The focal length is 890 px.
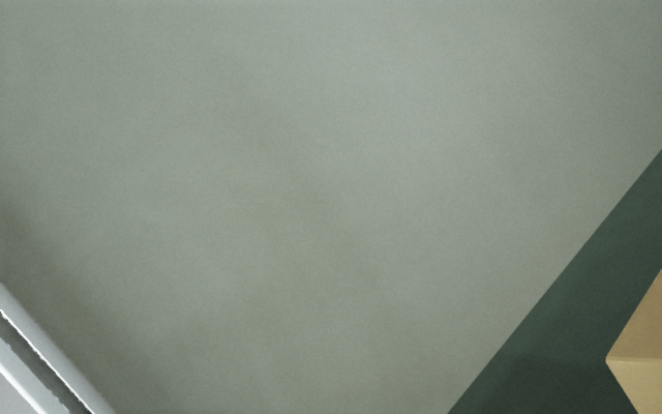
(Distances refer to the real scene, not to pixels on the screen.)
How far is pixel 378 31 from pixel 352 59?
3.3 centimetres

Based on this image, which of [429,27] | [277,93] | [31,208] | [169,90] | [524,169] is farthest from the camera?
[524,169]

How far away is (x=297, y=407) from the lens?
613mm

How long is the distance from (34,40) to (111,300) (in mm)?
162

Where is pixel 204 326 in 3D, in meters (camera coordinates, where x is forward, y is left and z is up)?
(0.580, 0.082, -0.077)

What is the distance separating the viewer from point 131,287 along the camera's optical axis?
55.6cm

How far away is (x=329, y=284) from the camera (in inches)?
24.84

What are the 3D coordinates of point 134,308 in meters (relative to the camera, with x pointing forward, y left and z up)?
(0.556, 0.122, -0.063)

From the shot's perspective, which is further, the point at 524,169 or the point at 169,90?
the point at 524,169

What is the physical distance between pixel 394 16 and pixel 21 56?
0.908 ft

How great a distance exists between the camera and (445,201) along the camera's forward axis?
0.69 meters

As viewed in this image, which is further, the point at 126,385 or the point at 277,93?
the point at 277,93

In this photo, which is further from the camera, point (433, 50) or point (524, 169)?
point (524, 169)

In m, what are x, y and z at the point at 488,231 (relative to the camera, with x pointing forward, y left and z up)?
(0.710, -0.125, -0.019)

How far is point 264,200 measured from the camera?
1.990 feet

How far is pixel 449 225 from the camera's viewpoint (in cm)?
69.0

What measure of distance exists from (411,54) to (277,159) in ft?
0.47

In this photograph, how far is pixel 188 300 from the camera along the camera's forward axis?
575 millimetres

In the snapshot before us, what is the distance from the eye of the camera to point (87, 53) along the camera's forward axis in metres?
0.55

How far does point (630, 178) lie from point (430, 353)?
0.874 ft

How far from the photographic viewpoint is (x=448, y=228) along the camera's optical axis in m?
0.69

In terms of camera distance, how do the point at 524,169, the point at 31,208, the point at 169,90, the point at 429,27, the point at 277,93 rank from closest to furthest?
the point at 31,208, the point at 169,90, the point at 277,93, the point at 429,27, the point at 524,169

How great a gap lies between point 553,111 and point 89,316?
42.2 cm
